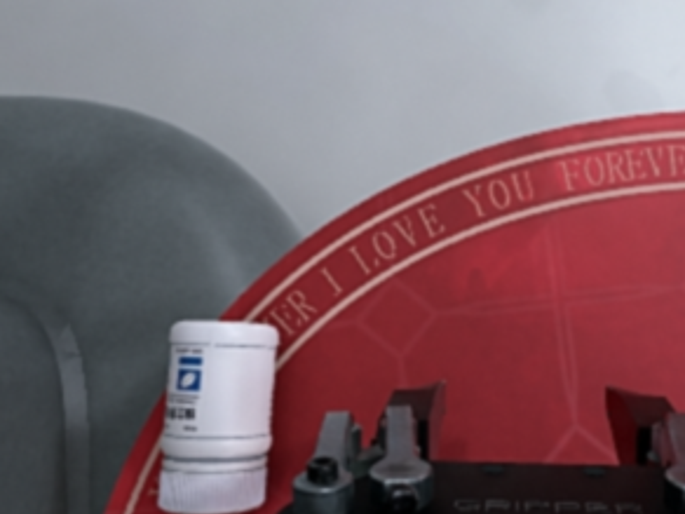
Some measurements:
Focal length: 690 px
Seen from the camera, the white pill bottle near 205,433 lies at a depth of 0.27 m.
The photo places pixel 24,207 at a depth of 0.53 m.
The real-world distance between the white pill bottle near 205,433 and pixel 90,449 is approximately 0.25 m.
The range from the camera to pixel 90,449 is 0.49 m.
The camera is separated from pixel 374,449 by 0.17 m.
Of pixel 127,193 and pixel 611,487, the one farther from the camera is pixel 127,193.
In camera coordinates, pixel 207,221 has a depth of 0.51 m.
